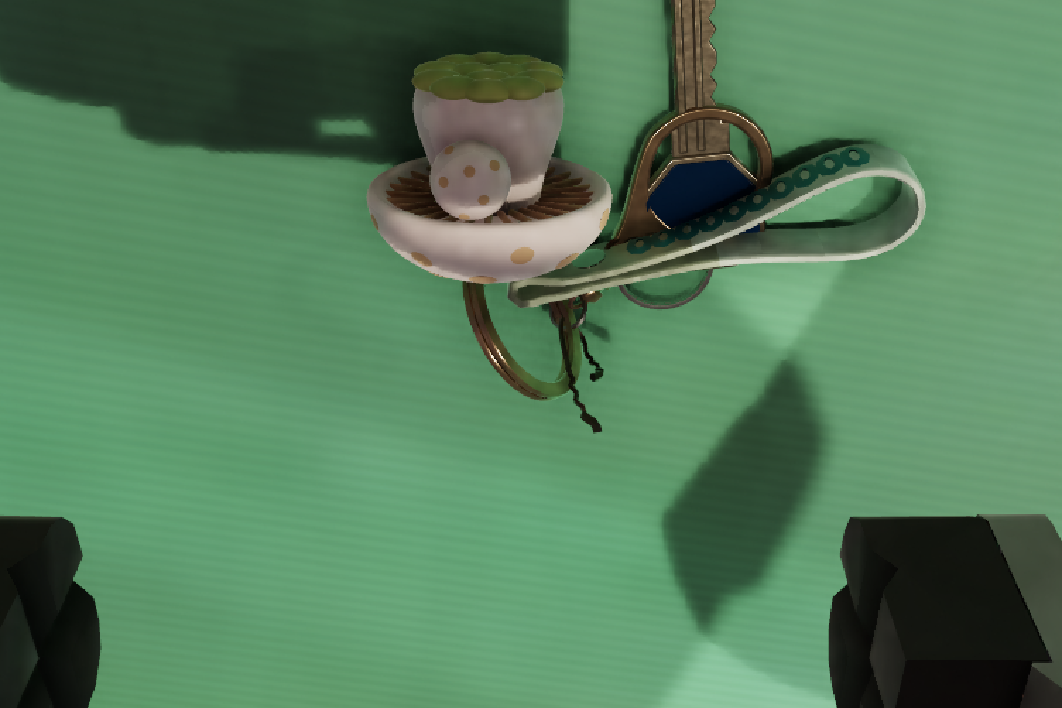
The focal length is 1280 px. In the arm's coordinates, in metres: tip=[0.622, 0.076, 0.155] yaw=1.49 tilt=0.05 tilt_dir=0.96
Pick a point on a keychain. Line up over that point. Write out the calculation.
Keychain: at (478, 126)
Where the gripper would land: (469, 2)
Offset right in the picture ≈ 0.002 m
Offset up in the picture ≈ -0.009 m
Picture right, in the arm's axes = (cos(yaw), sin(yaw)) = (cos(1.49), sin(1.49)) = (0.081, 0.997)
Picture up, in the arm's axes = (-sin(yaw), cos(yaw)) = (-0.997, 0.081)
Move = offset right · picture right + offset up · picture up = 0.002 · (0.081, 0.997) + (-0.009) · (-0.997, 0.081) = (0.009, 0.001) m
New position = tip + move = (0.622, 0.076) + (0.009, 0.001) = (0.631, 0.077) m
Length of the move = √(0.009² + 0.001²) = 0.009 m
Lined up to begin with (within 0.02 m)? 0.009 < 0.02, so yes
